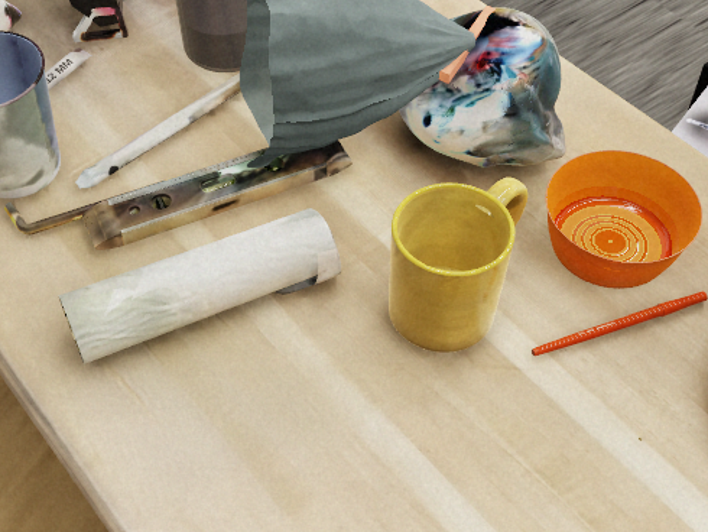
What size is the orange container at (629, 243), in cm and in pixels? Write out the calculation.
True span: about 11.8 cm
Edges: (547, 219), (701, 219)
Apparent span = 701 - 547 = 154 px
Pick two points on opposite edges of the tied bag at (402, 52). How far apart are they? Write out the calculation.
True span: about 25.5 cm
Edges: (242, 52), (557, 52)
Apparent span = 557 - 242 = 315 px
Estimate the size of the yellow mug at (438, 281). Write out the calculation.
True span: about 12.7 cm
Edges: (420, 348), (466, 185)
Apparent span = sqrt((466 - 420)^2 + (348 - 185)^2) = 169 px
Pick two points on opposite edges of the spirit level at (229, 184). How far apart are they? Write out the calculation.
True span: about 23.3 cm
Edges: (88, 231), (342, 147)
Apparent span = sqrt((342 - 88)^2 + (231 - 147)^2) = 268 px
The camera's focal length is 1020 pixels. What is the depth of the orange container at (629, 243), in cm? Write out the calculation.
Depth = focal length * true span / apparent span = 1020 * 11.8 / 154 = 78.2 cm
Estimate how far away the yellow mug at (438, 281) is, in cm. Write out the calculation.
Depth = focal length * true span / apparent span = 1020 * 12.7 / 169 = 76.7 cm
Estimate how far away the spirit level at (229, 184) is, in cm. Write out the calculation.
Depth = focal length * true span / apparent span = 1020 * 23.3 / 268 = 88.7 cm
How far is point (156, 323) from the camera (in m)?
0.765
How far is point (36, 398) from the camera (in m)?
0.768
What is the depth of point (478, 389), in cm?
75.7
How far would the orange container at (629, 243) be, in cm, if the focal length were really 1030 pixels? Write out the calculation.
Depth = focal length * true span / apparent span = 1030 * 11.8 / 154 = 78.9 cm
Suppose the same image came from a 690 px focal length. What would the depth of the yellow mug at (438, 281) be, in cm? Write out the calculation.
Depth = focal length * true span / apparent span = 690 * 12.7 / 169 = 51.9 cm
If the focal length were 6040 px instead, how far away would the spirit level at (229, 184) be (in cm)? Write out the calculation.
Depth = focal length * true span / apparent span = 6040 * 23.3 / 268 = 525.1 cm
